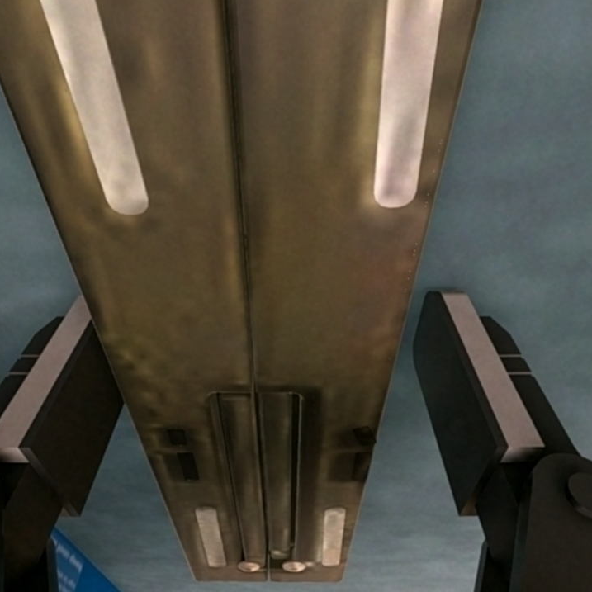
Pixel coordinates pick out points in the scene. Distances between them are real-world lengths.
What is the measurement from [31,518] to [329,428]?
0.185 ft

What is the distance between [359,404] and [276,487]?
4.7 cm

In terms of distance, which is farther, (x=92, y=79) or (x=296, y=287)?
(x=296, y=287)

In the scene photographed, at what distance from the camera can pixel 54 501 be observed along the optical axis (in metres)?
0.068

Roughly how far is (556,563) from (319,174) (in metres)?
0.053

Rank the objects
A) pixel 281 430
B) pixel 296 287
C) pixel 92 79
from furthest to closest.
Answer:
pixel 281 430
pixel 296 287
pixel 92 79

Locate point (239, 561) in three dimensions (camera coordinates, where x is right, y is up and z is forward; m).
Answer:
(-0.020, -0.093, 0.149)

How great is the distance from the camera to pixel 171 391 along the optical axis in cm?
8.6

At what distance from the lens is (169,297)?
70 mm

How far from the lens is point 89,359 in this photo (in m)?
0.075

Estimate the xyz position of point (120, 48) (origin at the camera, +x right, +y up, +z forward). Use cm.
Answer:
(-2.0, 2.8, 4.7)

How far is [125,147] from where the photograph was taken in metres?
0.053

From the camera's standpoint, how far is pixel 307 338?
76 mm

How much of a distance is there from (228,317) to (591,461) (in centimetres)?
5.7

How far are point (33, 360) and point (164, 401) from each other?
26 millimetres

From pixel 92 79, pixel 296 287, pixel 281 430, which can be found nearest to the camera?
pixel 92 79

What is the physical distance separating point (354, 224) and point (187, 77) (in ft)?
0.095

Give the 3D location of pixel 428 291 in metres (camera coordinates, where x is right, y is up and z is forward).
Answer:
(0.028, 0.001, 0.087)

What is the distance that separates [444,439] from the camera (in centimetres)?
7.9

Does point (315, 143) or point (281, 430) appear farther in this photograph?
point (281, 430)

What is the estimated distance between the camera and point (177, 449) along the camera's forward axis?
0.100 m

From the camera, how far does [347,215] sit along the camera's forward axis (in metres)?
0.060

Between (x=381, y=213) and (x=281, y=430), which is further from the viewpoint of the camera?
(x=281, y=430)
